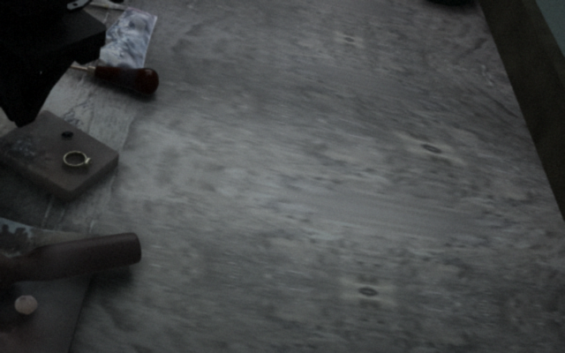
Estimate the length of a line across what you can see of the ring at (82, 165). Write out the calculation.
Real span ≈ 2.1 cm
Opposite edges: (62, 160), (91, 160)
Span in pixels = 91 - 62 = 29 px
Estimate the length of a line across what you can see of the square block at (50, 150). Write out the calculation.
Real span ≈ 8.0 cm
Opposite edges: (14, 128), (98, 181)
Span in pixels = √((98 - 14)² + (181 - 128)²) = 99 px
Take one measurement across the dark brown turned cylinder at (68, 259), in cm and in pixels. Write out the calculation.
Real span ≈ 2.4 cm
Opposite edges: (64, 241), (72, 277)
Span in pixels = √((72 - 64)² + (277 - 241)²) = 37 px
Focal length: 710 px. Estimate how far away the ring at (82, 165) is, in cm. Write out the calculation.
Depth = focal length × real span / span in pixels = 710 × 2.1 / 29 = 51.4 cm
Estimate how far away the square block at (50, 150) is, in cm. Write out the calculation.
Depth = focal length × real span / span in pixels = 710 × 8.0 / 99 = 57.4 cm
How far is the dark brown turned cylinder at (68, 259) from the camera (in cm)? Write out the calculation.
Depth = focal length × real span / span in pixels = 710 × 2.4 / 37 = 46.1 cm
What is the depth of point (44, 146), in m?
0.547
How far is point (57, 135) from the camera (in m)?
0.560
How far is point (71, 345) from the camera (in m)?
0.439
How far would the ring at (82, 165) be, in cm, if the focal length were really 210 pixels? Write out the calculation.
Depth = focal length × real span / span in pixels = 210 × 2.1 / 29 = 15.2 cm
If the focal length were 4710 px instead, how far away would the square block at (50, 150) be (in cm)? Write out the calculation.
Depth = focal length × real span / span in pixels = 4710 × 8.0 / 99 = 380.6 cm
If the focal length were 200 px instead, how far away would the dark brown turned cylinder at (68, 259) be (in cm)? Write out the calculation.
Depth = focal length × real span / span in pixels = 200 × 2.4 / 37 = 13.0 cm
